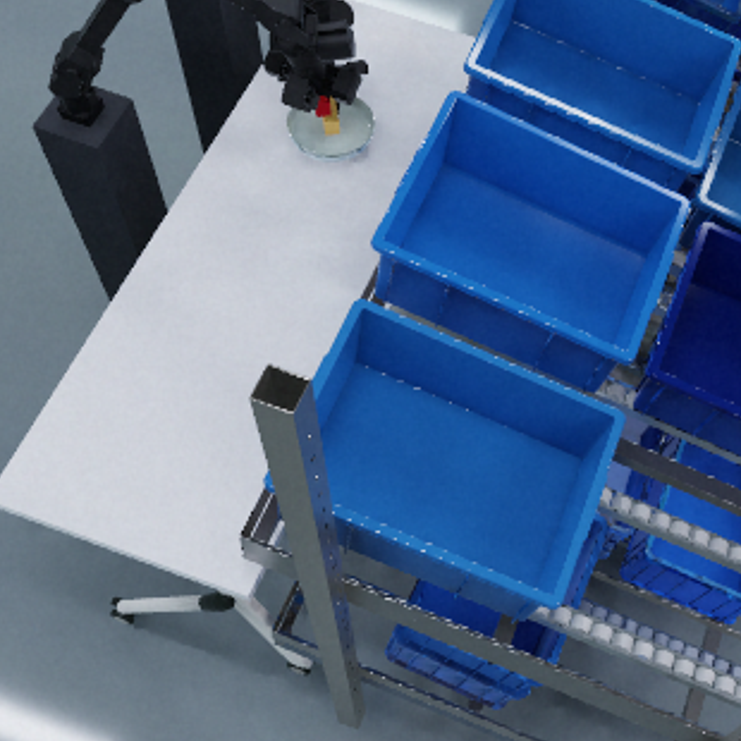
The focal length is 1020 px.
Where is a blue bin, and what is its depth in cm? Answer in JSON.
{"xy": [495, 230], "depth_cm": 194.2}
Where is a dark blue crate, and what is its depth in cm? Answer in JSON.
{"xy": [732, 357], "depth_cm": 195.2}
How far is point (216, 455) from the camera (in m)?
1.849
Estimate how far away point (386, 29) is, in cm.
231.7
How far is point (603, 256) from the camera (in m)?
1.972
